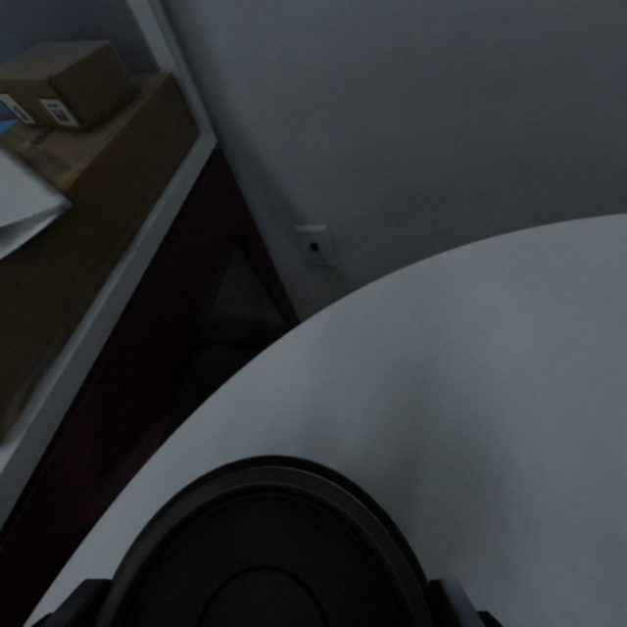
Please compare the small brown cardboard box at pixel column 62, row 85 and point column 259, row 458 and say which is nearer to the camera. point column 259, row 458
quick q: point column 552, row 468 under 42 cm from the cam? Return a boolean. true
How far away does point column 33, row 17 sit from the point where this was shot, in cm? 38
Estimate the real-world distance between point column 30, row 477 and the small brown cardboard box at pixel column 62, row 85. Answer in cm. 36
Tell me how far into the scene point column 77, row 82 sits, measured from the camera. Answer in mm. 319
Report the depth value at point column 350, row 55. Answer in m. 0.40
